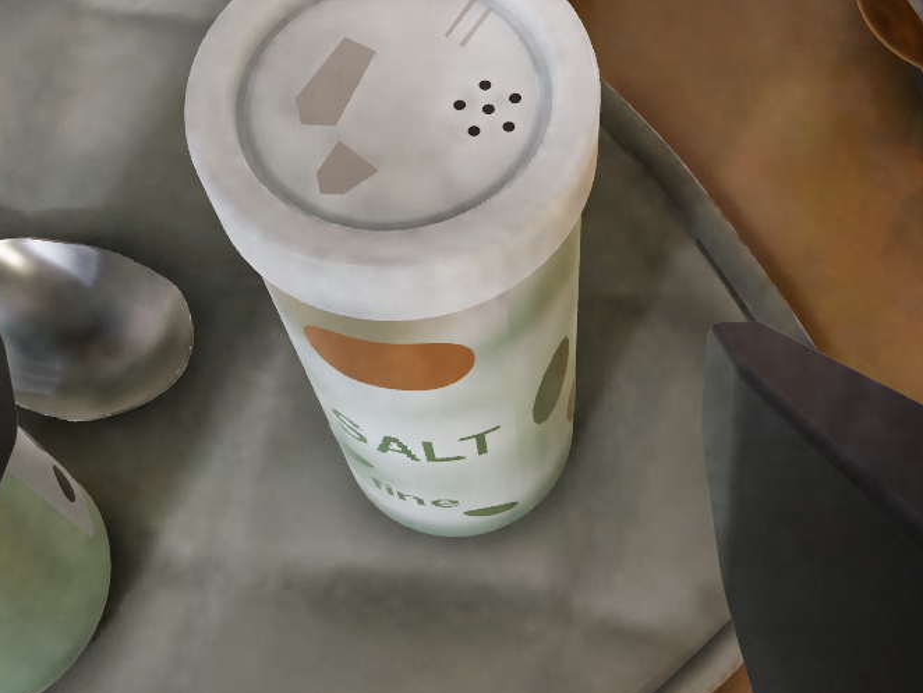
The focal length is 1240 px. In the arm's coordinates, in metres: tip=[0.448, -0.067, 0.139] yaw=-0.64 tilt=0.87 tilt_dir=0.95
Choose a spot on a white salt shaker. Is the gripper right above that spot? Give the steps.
White salt shaker: pixel (382, 53)
Where the gripper would land: (451, 633)
Gap right in the image ≈ -0.001 m
Gap up in the image ≈ 0.039 m
Image right, in the arm's axes = (cos(yaw), sin(yaw)) = (cos(-0.64), sin(-0.64)) = (0.802, -0.597)
Image up, in the arm's axes = (-sin(yaw), cos(yaw)) = (0.597, 0.802)
Move = gap right × image right + gap up × image up = -0.001 × (0.802, -0.597) + 0.039 × (0.597, 0.802) = (0.022, 0.032) m
Target = tip + move = (0.448, -0.067) + (0.022, 0.032) = (0.470, -0.035) m
Distance to move = √(0.022² + 0.032²) = 0.039 m
Lined up (within 0.02 m)? 0.039 ≥ 0.02, so no
